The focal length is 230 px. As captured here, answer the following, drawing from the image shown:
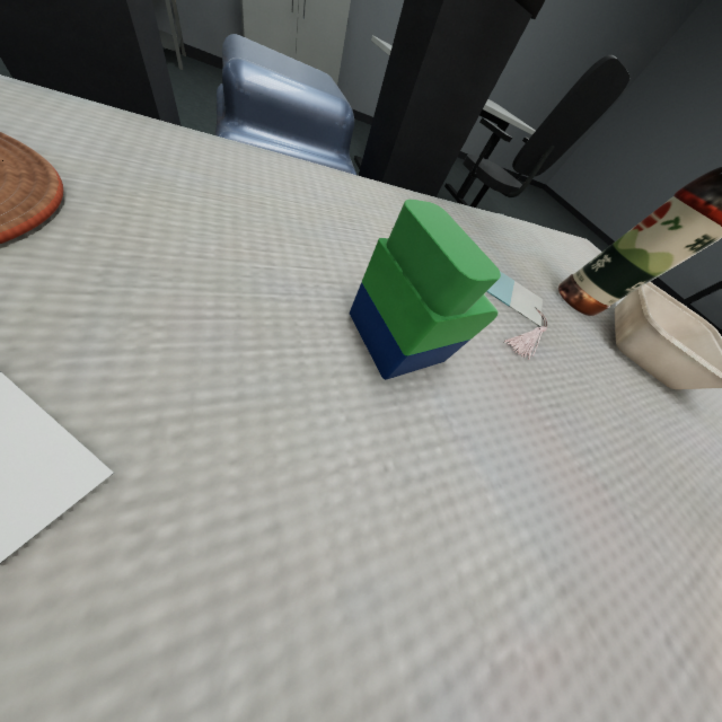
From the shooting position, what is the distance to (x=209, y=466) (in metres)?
0.106

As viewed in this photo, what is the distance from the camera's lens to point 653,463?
0.208 metres

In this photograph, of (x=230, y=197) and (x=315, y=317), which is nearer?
(x=315, y=317)

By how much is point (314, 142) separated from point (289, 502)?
1.884ft

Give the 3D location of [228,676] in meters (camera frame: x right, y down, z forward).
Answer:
(-0.045, 0.107, 0.078)

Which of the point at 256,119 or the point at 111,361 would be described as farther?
the point at 256,119

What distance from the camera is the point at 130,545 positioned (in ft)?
0.283

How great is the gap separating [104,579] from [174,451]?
1.68 inches

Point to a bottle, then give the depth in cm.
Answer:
(609, 278), 28.9 cm

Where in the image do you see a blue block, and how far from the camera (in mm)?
(385,363), 155 mm

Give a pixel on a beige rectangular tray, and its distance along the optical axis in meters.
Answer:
(669, 341), 0.260 meters

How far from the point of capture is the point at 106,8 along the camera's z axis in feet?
0.835

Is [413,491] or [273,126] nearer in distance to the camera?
[413,491]

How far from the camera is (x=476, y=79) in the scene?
1.235ft

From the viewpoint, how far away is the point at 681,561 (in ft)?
0.532

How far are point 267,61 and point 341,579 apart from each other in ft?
2.205

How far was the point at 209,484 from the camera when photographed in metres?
0.103

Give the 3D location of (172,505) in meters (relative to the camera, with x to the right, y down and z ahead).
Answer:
(-0.078, 0.060, 0.095)

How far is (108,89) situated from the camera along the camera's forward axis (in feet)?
0.982

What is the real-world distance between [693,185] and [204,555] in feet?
1.613

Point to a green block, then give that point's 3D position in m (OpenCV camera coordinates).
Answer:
(434, 261), at (0.034, -0.045, 0.105)
